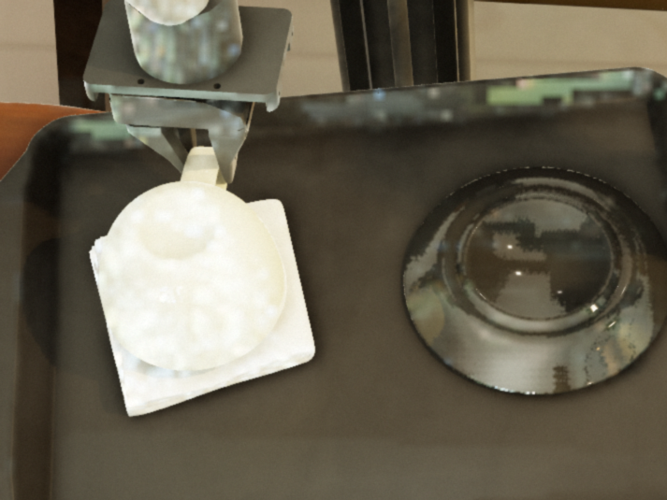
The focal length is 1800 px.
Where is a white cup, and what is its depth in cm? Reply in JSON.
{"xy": [212, 307], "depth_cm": 94.8}
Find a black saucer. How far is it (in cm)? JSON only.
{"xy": [535, 307], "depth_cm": 99.9}
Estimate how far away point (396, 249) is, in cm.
104.7
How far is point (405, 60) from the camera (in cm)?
135.1
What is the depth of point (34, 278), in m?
1.024
